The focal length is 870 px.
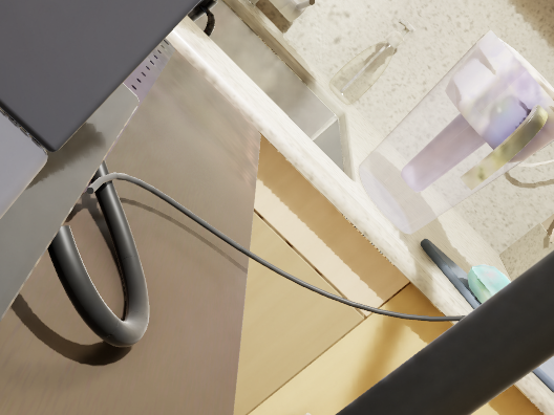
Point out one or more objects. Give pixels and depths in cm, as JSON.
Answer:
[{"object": "water filter pitcher", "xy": [424, 146], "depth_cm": 114.1}, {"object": "clear soap dispenser", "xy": [357, 85], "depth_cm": 156.8}, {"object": "pitcher reservoir", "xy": [502, 103], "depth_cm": 107.5}]

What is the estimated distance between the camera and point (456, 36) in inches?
63.46

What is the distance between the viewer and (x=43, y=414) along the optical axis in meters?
0.372

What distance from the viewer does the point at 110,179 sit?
531mm

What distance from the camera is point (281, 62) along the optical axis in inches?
59.97

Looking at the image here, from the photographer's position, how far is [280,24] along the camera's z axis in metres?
1.617

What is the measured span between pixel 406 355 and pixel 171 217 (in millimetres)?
641

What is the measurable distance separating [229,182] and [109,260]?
0.964ft

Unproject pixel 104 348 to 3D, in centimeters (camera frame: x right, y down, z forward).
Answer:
(-8.9, 7.3, 44.6)

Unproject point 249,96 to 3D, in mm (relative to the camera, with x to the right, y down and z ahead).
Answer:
(-34, -134, 1061)

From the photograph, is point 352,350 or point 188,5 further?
point 352,350

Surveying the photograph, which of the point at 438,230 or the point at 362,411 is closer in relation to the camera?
the point at 362,411

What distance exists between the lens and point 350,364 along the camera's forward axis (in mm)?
1201

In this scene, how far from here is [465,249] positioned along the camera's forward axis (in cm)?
148.9

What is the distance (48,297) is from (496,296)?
0.724 ft

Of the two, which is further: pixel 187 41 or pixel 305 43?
pixel 305 43

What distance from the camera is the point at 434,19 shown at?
1603mm

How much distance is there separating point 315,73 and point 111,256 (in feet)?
3.630
